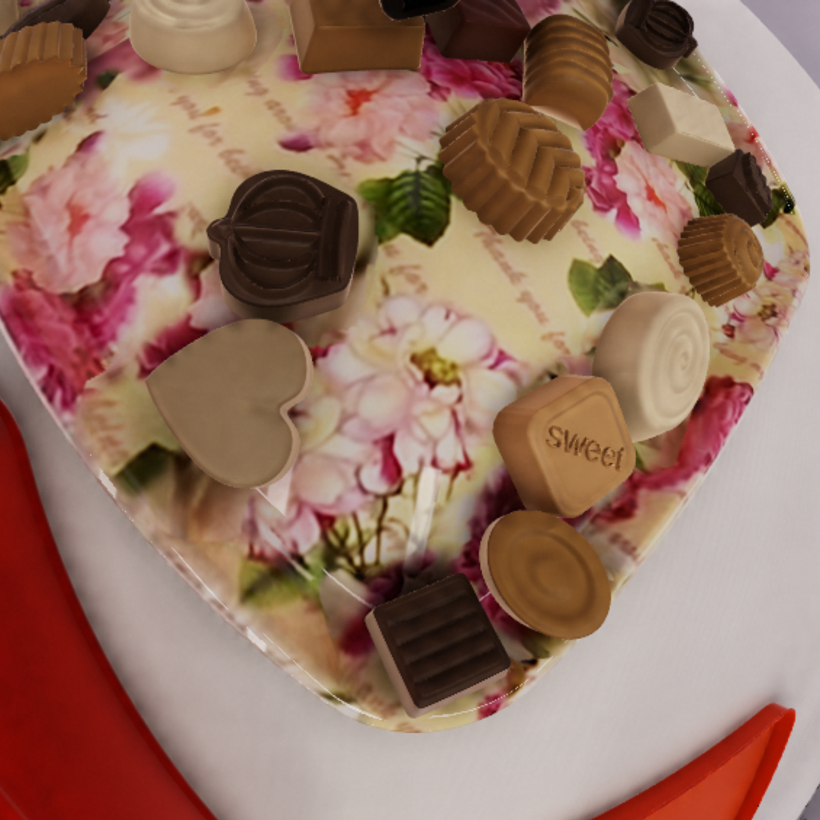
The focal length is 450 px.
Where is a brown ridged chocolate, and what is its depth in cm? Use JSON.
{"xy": [494, 176], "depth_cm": 7.9}
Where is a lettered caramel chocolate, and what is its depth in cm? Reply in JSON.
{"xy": [536, 440], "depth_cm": 8.1}
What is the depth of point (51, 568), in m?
0.063
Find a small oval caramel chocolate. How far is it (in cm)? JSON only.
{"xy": [518, 571], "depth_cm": 7.4}
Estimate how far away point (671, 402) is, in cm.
8.9
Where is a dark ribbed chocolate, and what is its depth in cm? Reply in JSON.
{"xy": [425, 672], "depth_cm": 6.5}
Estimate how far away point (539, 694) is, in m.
0.102
